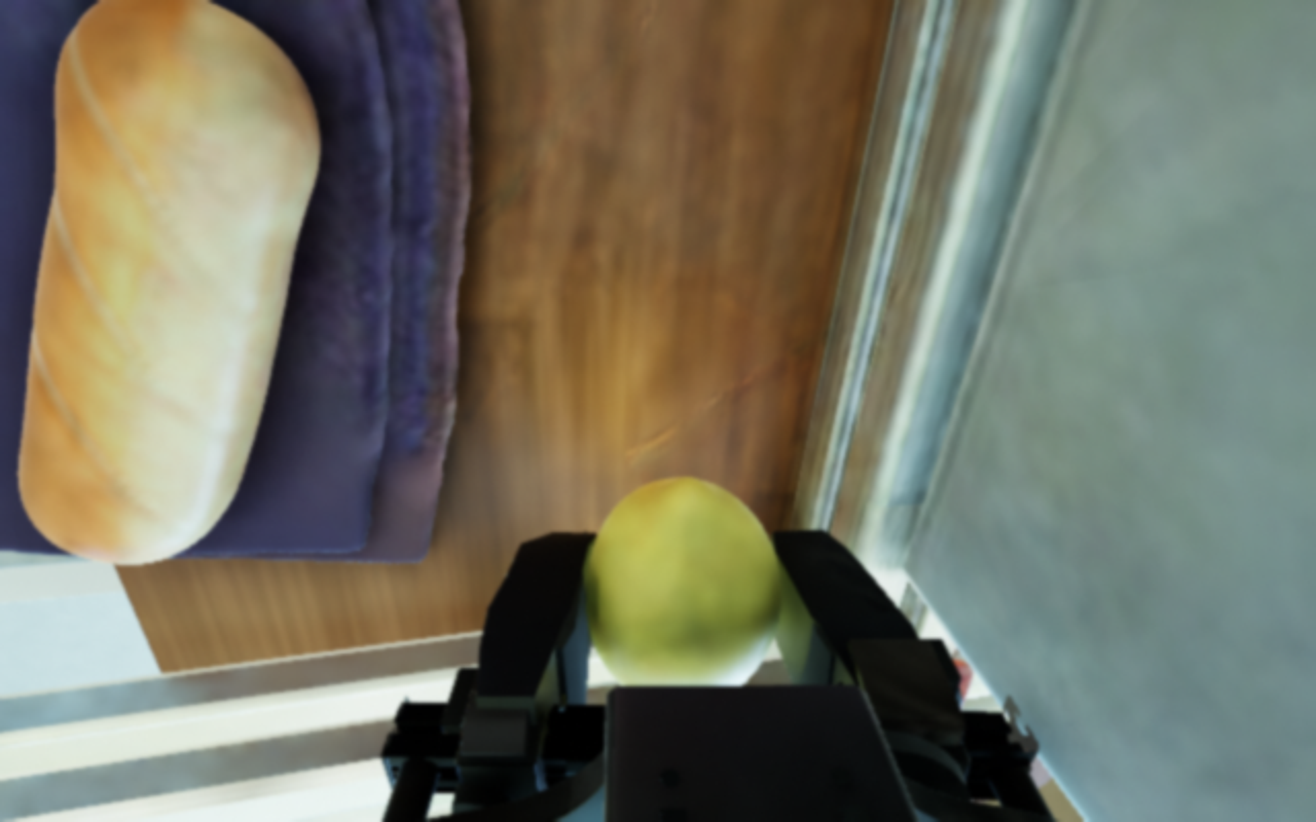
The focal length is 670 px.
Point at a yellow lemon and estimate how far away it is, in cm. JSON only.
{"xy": [663, 582], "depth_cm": 11.7}
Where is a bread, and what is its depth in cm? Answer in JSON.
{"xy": [142, 99], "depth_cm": 8.7}
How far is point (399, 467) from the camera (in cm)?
15.5
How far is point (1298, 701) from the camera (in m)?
0.078
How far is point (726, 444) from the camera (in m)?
0.181
